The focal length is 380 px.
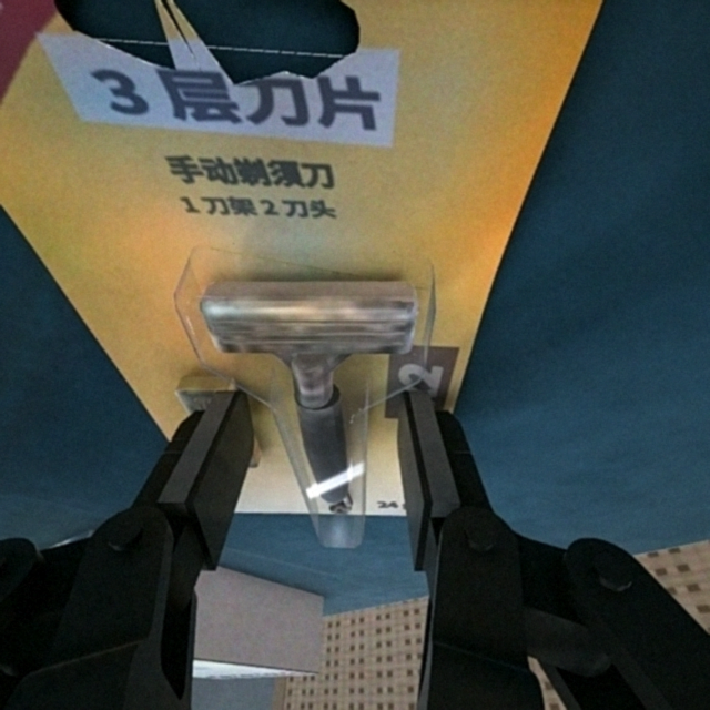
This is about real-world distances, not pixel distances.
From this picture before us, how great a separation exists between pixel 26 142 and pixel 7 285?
0.04 metres

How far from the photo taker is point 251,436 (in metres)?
0.11

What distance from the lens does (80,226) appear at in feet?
0.24

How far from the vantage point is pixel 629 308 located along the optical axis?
3.45 inches

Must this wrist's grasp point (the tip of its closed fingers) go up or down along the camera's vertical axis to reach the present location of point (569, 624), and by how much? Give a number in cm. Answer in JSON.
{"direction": "down", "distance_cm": 2.0}

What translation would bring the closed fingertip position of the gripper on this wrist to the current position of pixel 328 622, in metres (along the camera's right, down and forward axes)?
(-0.042, 0.495, 0.633)

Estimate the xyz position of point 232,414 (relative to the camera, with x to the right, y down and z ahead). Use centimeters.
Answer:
(-2.9, 1.4, 9.1)

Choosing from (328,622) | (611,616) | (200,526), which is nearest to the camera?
(611,616)

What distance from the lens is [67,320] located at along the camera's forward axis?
3.66 inches

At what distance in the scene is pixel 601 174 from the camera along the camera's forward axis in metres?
0.07

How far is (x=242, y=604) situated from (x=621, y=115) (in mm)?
294

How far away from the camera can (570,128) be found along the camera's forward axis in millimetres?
61

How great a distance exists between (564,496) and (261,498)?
128 millimetres

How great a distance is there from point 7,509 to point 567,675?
23.5 cm

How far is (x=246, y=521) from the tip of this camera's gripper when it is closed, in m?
0.12

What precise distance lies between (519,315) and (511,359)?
1.6 cm

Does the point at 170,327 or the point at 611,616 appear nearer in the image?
the point at 611,616

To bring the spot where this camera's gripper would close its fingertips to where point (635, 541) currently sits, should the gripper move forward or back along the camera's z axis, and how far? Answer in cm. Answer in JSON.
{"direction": "forward", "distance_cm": 9.8}

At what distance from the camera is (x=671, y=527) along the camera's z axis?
0.606ft

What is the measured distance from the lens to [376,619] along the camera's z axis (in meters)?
0.67

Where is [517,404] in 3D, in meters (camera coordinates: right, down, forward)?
(0.049, 0.015, 0.115)

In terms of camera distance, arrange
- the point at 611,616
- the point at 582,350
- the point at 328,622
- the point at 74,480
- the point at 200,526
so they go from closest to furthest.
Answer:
the point at 611,616 < the point at 200,526 < the point at 582,350 < the point at 74,480 < the point at 328,622

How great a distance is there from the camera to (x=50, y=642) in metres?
0.06

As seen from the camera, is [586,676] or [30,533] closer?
[586,676]

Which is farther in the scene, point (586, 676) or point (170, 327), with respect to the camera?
point (170, 327)

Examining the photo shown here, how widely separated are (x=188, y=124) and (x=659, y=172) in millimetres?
78

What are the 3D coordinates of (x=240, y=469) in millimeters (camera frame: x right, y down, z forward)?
(-29, 29, 98)
